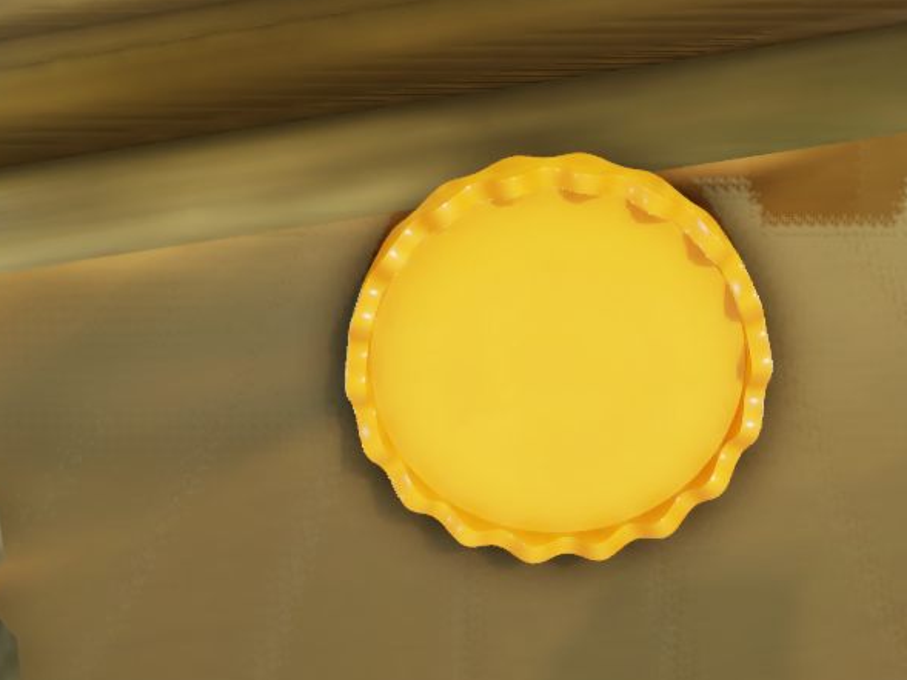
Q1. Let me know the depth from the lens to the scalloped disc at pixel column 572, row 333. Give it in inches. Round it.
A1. Estimated at 4 inches.

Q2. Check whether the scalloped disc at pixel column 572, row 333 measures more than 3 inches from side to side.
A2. no

